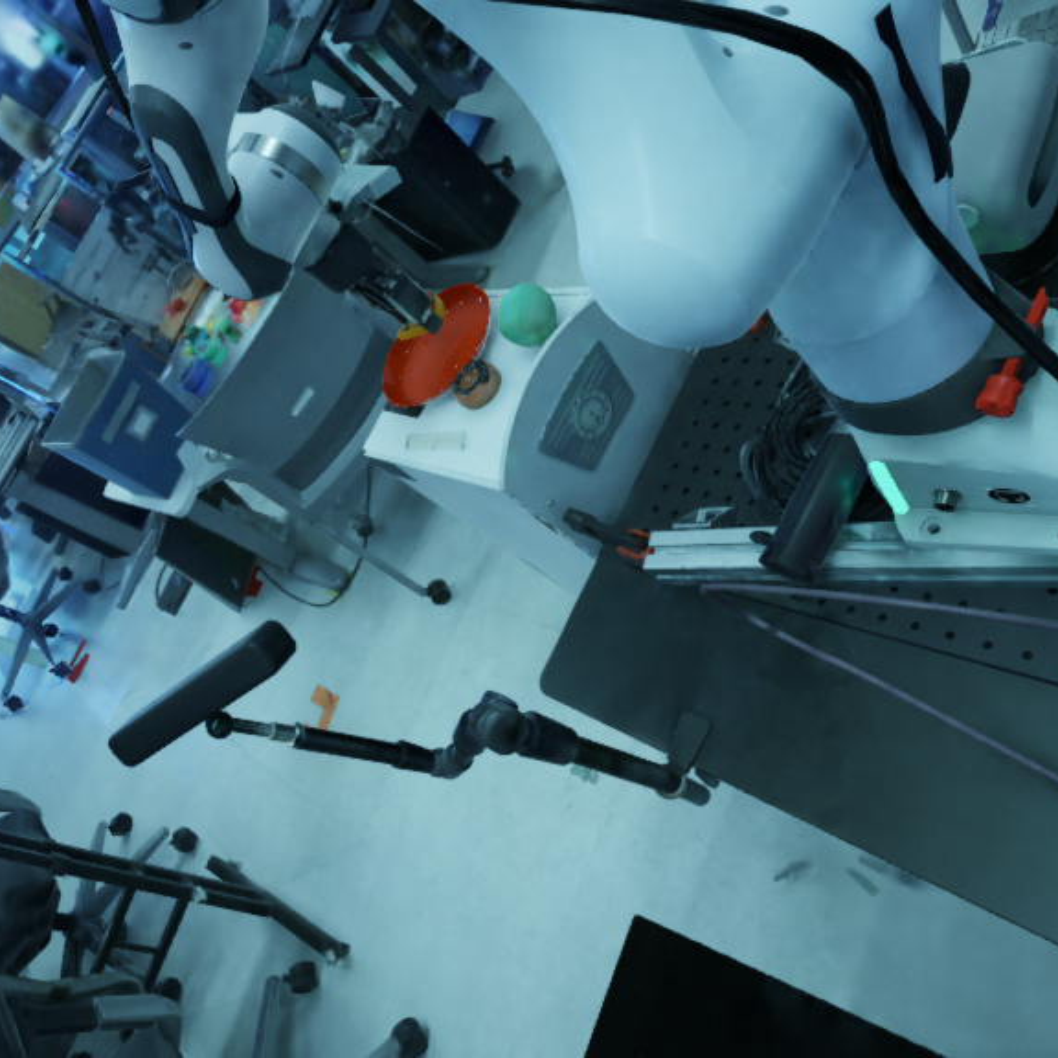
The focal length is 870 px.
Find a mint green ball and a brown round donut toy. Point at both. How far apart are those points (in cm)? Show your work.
Mint green ball: pixel (517, 318), depth ≈ 94.8 cm
Brown round donut toy: pixel (483, 375), depth ≈ 99.5 cm
Offset in the image plane ≈ 6.3 cm
Depth offset = 99.5 - 94.8 = 4.7 cm
Total distance = sqrt(offset in the image plane^2 + depth offset^2) = sqrt(6.3^2 + 4.7^2) = 7.9 cm
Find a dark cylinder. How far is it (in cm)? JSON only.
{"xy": [816, 524], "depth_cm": 68.0}
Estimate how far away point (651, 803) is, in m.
1.555
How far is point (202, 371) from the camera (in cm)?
229.9
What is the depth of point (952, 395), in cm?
52.6
